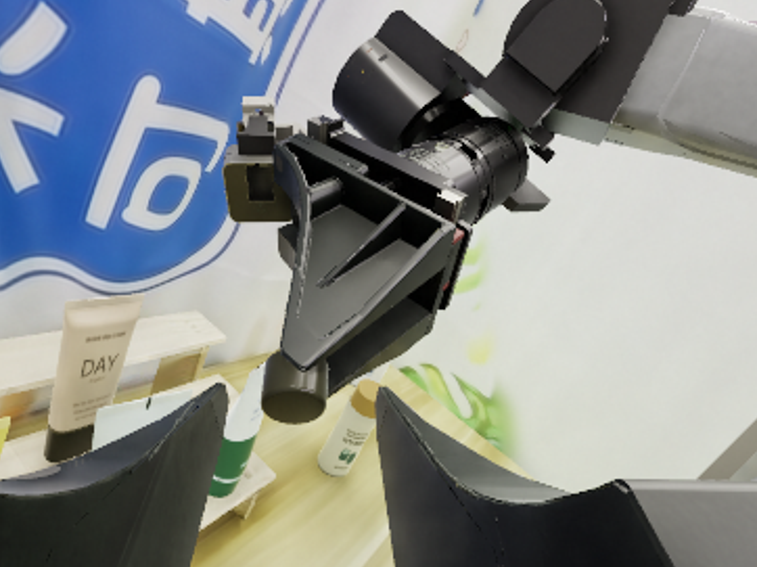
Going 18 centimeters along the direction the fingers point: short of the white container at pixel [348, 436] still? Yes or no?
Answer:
No
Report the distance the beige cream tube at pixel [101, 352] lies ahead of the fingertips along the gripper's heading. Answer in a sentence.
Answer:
Projected onto the approach axis, the distance from the fingertips to the beige cream tube at pixel [101, 352] comes to 7 centimeters.
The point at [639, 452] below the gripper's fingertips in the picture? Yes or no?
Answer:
Yes.
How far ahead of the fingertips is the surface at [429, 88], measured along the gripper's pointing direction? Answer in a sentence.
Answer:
The along-axis distance from the fingertips to the surface at [429, 88] works out to 18 centimeters.
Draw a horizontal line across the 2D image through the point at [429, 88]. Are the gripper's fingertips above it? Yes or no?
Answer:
No.
